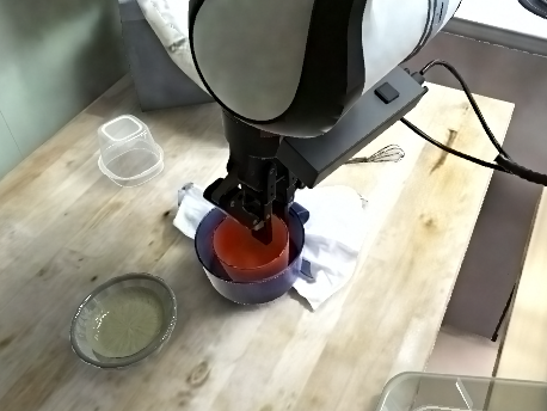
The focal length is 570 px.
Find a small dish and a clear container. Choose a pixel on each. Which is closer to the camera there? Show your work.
Small dish: at (137, 320), depth ~ 53.5 cm
Clear container: at (126, 139), depth ~ 62.9 cm
Depths: 53.5 < 62.9
Closer: small dish
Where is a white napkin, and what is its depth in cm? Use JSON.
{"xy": [339, 246], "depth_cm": 59.9}
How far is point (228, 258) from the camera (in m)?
0.580
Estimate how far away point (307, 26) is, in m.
0.245
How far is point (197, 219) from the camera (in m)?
0.609
